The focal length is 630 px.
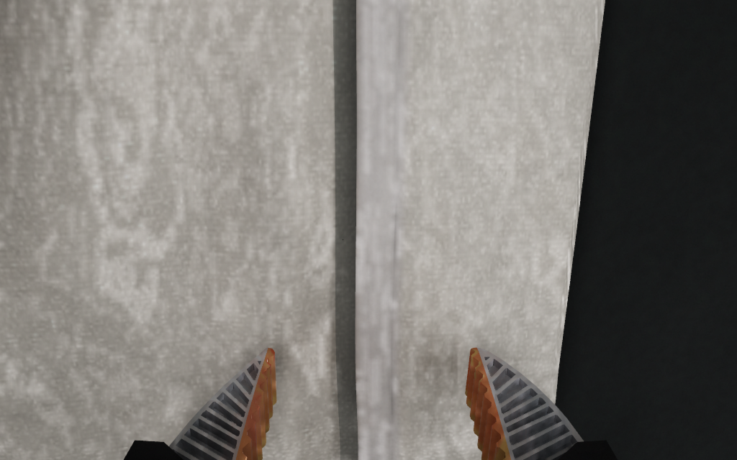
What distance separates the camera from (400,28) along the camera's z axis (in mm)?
142

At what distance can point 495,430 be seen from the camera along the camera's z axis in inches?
5.32

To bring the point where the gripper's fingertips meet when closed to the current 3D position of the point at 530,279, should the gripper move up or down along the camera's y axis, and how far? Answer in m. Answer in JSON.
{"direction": "up", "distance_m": 0.026}

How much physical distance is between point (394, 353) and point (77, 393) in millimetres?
85

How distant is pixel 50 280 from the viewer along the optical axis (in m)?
0.155

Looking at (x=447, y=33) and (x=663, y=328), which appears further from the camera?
(x=663, y=328)

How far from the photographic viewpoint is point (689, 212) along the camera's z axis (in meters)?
0.186

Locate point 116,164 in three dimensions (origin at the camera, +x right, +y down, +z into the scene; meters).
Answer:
(-0.059, -0.015, 0.147)

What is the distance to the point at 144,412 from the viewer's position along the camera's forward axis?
172 mm

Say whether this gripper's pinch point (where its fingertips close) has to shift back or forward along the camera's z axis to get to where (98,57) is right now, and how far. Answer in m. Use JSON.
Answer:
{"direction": "back", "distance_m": 0.023}

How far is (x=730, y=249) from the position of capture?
19.3 cm

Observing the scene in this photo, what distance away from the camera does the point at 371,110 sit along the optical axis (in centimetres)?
14.6

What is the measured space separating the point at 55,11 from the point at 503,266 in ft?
0.401

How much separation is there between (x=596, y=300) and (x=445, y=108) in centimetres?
8.2

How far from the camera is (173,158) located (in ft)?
0.499

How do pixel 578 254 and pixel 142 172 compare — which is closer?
pixel 142 172

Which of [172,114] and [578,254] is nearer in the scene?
[172,114]

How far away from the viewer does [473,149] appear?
156mm

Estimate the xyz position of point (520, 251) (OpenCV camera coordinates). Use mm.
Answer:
(41, 6, 170)

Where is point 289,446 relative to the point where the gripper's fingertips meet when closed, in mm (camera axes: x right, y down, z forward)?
(-24, 24, 23)

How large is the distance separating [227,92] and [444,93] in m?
0.051

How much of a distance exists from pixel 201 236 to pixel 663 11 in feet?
0.436

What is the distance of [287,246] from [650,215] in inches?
4.19

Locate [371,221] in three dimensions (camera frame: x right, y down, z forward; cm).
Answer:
(0.1, -0.2, 15.4)

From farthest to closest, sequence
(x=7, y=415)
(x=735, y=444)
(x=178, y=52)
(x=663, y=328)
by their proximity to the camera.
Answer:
(x=735, y=444) → (x=663, y=328) → (x=7, y=415) → (x=178, y=52)

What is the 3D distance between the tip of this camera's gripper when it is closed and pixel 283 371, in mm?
28

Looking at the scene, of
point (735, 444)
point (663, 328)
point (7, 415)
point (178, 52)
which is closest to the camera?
point (178, 52)
